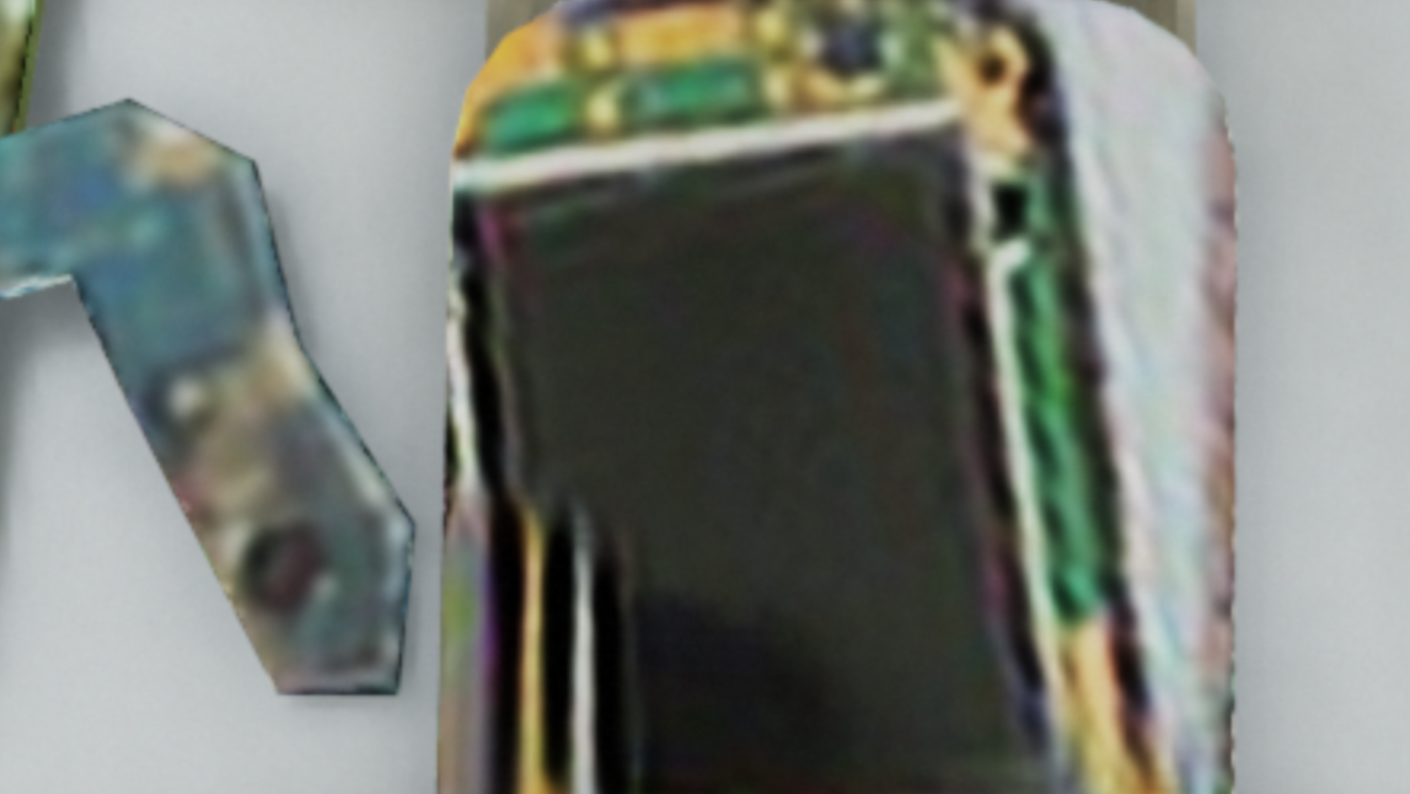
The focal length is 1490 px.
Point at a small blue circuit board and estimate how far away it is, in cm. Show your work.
Location: (183, 352)
Edges: (45, 124), (297, 694)
Span in the image = √((297 - 45)² + (694 - 124)²) = 623 px
Actual span ≈ 4.4 cm
Depth = focal length · actual span / span in the image = 1490 · 4.4 / 623 = 10.5 cm
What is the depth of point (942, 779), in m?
0.092
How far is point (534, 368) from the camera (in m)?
0.094
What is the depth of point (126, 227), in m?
0.106
